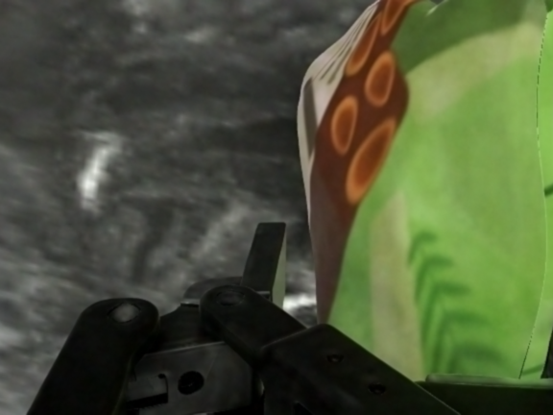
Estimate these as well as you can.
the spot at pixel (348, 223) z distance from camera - 150 millimeters
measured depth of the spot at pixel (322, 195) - 168 millimeters
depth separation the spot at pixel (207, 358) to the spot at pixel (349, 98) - 48 millimeters
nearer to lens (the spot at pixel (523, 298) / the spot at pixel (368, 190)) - the spot at pixel (523, 298)
